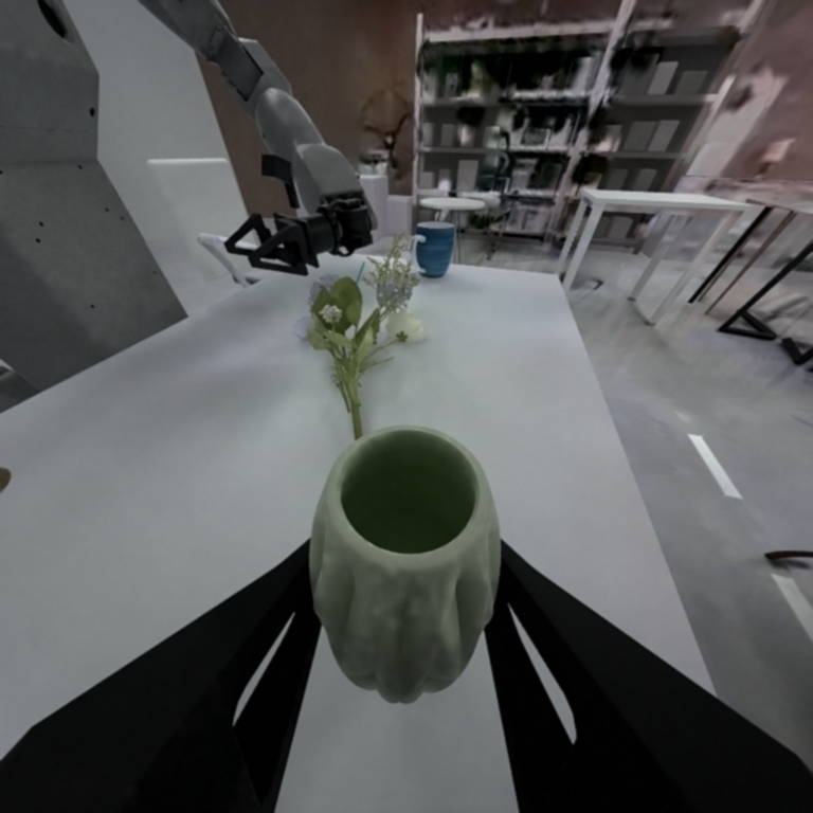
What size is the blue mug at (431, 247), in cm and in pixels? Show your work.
Real size ~ 11.6 cm
Edge pixels: (429, 278), (434, 221)
Size in pixels = sqrt((434 - 429)**2 + (278 - 221)**2) = 57 px
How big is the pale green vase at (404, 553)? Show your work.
Real size ~ 6.4 cm
Edge pixels: (404, 424), (404, 703)
Size in pixels = 703 - 424 = 279 px
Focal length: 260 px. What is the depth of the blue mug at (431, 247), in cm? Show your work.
Distance from the camera = focal length * real size / size in pixels = 260 * 11.6 / 57 = 52.9 cm
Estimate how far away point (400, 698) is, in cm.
6.3
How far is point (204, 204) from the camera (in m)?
1.38
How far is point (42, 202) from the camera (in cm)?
30.5
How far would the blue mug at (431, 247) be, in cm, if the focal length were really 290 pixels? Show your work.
Distance from the camera = focal length * real size / size in pixels = 290 * 11.6 / 57 = 59.0 cm
